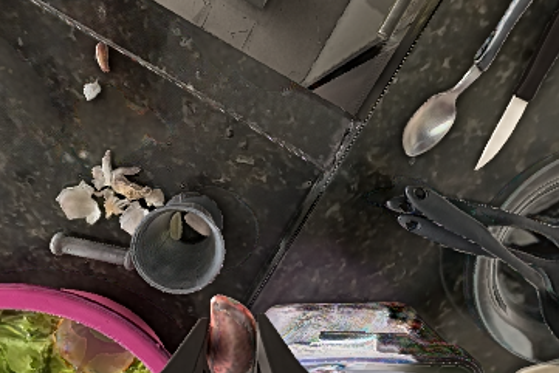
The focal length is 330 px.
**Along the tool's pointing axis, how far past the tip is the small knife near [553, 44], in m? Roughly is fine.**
0.22 m

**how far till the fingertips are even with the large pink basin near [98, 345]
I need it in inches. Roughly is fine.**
6 in

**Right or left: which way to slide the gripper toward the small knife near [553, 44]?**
Right

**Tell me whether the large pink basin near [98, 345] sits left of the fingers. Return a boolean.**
True

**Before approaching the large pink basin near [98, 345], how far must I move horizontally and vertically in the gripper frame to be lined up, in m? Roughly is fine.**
Left 0.13 m, down 0.16 m

